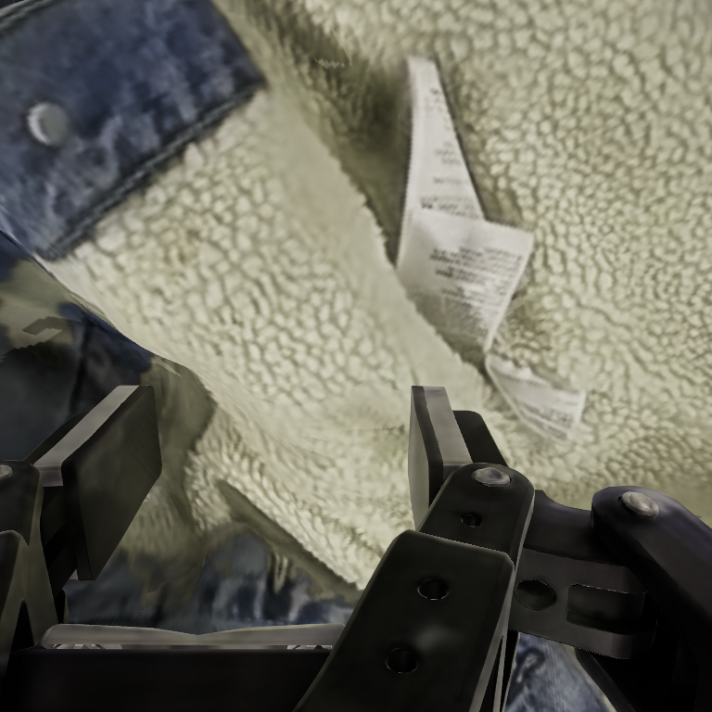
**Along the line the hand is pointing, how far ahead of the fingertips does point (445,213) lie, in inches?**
2.6 inches.

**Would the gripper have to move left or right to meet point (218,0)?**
Left.

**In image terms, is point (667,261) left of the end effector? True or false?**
False.

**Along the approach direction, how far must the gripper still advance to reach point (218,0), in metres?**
0.065 metres.

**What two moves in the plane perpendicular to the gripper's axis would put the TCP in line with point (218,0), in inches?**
0.9 inches to the left, then 3.8 inches up.

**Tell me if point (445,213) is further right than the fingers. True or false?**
True.

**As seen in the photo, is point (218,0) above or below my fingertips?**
Above.

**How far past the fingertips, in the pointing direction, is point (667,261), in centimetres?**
7.5 centimetres.

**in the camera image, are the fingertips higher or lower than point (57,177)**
Lower.

